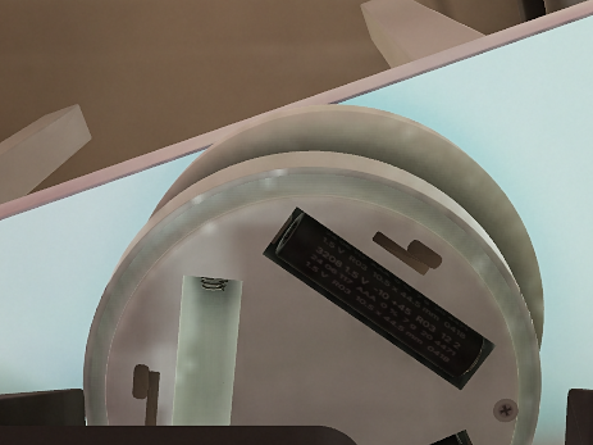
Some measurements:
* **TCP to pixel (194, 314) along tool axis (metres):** 0.019
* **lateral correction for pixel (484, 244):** right
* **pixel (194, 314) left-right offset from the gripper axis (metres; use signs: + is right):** -0.026
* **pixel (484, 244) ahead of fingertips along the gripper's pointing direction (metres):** 0.014
